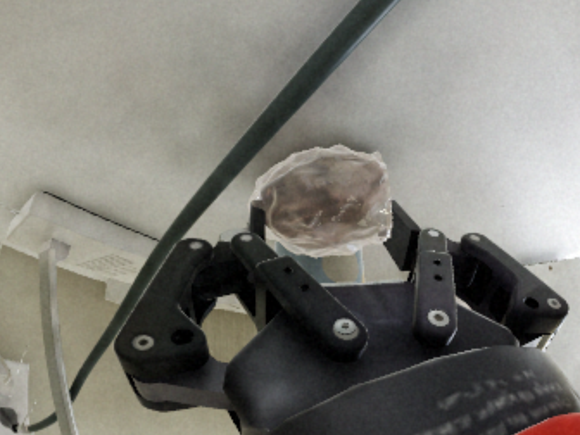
Pixel x=102, y=107 has a depth from the camera of 0.116 m.
Pixel x=258, y=47 is at a depth of 0.096 m.
Of pixel x=164, y=337 and pixel x=401, y=54, the camera is farther from pixel x=401, y=54.
Depth-wise, of pixel x=28, y=304 and pixel x=492, y=113, the nearer is pixel x=492, y=113.
The camera sees pixel x=513, y=106 at a depth of 0.120 m.
A string stretched from pixel x=258, y=47 to pixel x=492, y=113 would measure 0.111 m.
